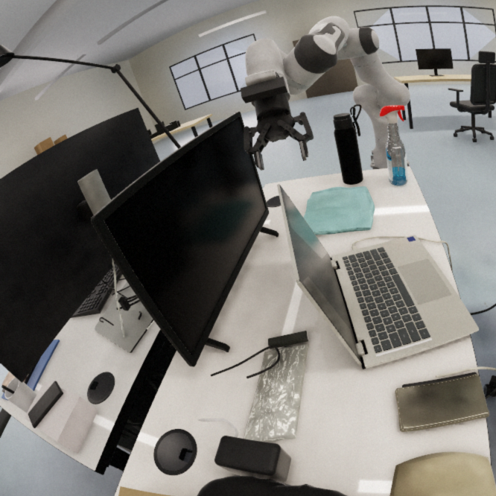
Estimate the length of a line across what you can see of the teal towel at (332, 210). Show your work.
True size ≈ 21.5 cm
Endpoints: (305, 211), (374, 209)
Size in the image = √((374 - 305)² + (211 - 209)²) = 69 px
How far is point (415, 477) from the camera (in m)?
0.298
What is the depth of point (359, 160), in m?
0.969
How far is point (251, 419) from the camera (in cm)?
44.8
